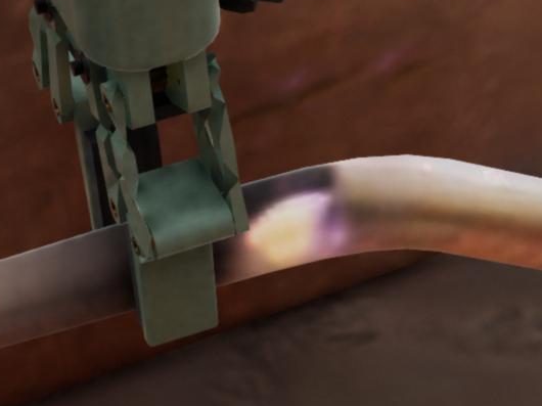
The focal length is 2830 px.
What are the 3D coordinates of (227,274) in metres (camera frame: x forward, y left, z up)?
(0.870, 0.013, -0.022)

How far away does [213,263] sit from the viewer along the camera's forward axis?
846mm

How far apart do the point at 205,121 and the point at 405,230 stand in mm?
95

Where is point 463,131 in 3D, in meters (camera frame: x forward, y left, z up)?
(1.103, -0.075, 0.028)

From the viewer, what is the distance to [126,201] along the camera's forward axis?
2.627 ft

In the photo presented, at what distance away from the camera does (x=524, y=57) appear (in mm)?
1092

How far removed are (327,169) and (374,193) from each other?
17mm

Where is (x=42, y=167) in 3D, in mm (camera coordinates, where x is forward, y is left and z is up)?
(1025, 83, 13)

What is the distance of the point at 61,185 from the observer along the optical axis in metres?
1.035

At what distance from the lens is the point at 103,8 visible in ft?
2.493

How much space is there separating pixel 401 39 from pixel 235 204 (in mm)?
266

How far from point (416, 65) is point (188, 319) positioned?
244mm

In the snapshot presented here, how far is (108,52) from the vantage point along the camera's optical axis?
2.525 ft

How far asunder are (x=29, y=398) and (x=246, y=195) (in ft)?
0.827

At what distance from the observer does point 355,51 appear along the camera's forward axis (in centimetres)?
105.2

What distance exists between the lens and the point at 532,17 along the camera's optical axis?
108.0 centimetres

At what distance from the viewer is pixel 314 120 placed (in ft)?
3.497
